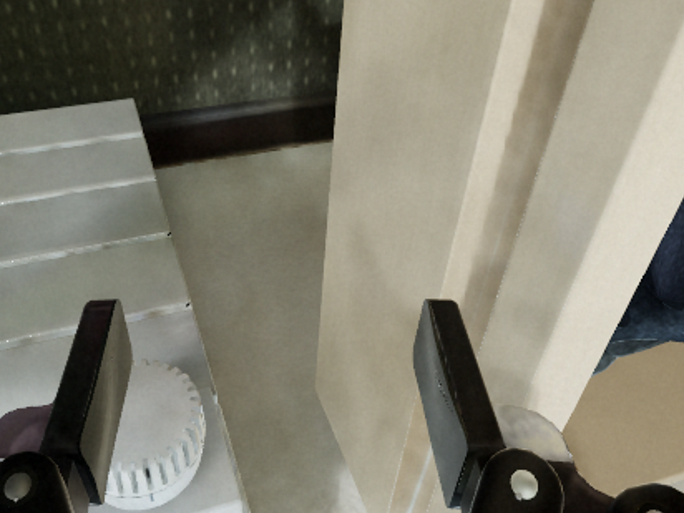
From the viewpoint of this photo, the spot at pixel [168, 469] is 258 mm away.
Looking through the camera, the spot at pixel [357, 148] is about 232 mm away.
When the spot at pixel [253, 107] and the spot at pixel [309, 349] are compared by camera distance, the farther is the spot at pixel [253, 107].
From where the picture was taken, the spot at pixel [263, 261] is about 595 mm away.
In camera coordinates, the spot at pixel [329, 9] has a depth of 777 mm.
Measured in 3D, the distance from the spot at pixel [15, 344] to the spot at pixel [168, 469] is 157 mm.
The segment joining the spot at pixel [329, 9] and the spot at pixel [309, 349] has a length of 473 mm.
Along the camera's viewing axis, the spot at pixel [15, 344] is 350 mm out.
